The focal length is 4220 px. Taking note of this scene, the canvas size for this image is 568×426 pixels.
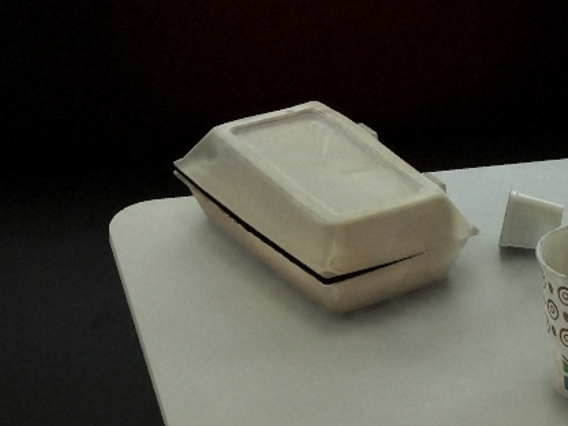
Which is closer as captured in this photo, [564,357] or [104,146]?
[564,357]

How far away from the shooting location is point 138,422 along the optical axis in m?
3.613

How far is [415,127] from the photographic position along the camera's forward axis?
4013mm

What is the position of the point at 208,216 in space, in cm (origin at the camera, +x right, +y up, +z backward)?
(-6.1, -0.3, -338.7)

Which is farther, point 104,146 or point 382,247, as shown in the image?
point 104,146

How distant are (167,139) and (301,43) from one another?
6.14 inches

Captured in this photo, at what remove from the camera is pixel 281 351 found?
3.216m

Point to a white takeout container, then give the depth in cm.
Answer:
(250, 179), 330.5 cm

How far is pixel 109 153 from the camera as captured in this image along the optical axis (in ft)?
13.036

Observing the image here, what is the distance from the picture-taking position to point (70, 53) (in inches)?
154.69

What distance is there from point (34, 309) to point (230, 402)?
0.645m

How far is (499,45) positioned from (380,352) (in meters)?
0.836

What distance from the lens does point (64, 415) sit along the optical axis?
142.63 inches

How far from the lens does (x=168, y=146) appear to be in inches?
156.68

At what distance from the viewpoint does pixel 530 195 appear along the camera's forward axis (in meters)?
3.337

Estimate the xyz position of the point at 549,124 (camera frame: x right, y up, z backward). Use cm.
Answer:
(25.4, 8.4, -403.4)
